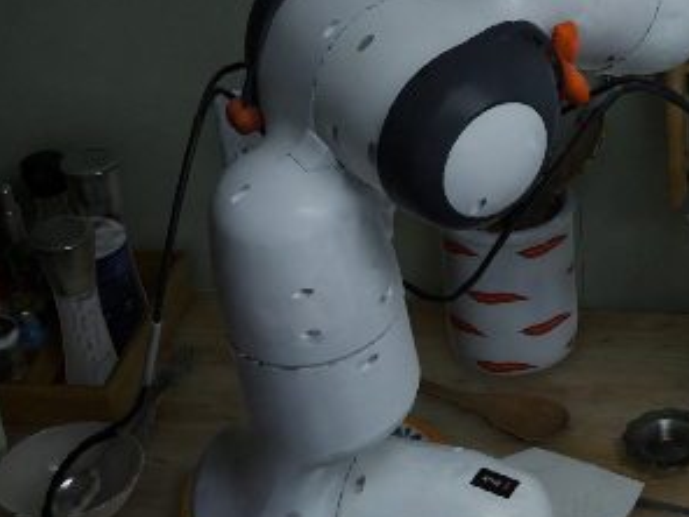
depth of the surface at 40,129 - 201.7 centimeters
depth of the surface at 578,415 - 180.2 centimeters
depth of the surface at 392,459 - 116.9 centimeters
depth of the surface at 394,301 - 105.7 centimeters
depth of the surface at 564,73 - 100.4 centimeters
